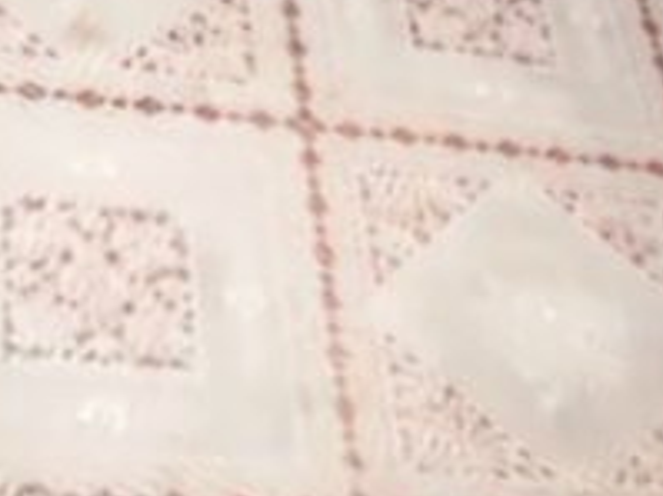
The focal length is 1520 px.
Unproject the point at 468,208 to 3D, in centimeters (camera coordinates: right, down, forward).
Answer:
(4.3, -1.3, 48.6)

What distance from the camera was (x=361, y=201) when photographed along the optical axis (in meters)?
0.47

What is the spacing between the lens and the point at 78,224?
430 mm

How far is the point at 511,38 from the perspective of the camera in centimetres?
53.9

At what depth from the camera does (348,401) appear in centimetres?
42.9

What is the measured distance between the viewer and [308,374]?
429 millimetres

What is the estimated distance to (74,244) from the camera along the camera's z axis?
0.43 metres

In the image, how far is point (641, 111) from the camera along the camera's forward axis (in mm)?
540

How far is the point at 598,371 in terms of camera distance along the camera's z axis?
46.7 centimetres

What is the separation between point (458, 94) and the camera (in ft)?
1.69

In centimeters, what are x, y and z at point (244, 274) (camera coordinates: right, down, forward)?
(-2.5, 0.8, 44.1)
